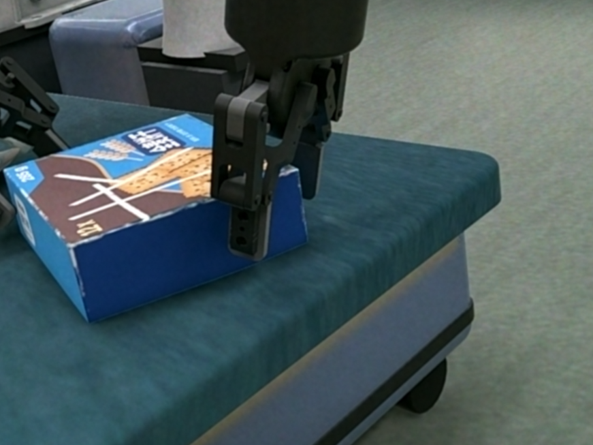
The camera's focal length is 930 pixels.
does the spot at column 521, row 239 sit further than 3 metres away from the lens
no
Estimate depth: the spot at column 444, row 265. In m, please.
1.47
Using depth, how far is the spot at column 444, row 265 from the spot at column 406, row 182? In m, please.
0.85
Is it the case that the spot at column 406, row 182 is closer to the camera than the spot at column 566, row 339?
yes
The spot at column 214, row 334 vs the spot at column 464, row 244, which is nearer the lens?
spot at column 214, row 334
Say the depth of the spot at column 171, row 379. In m, please.
0.46
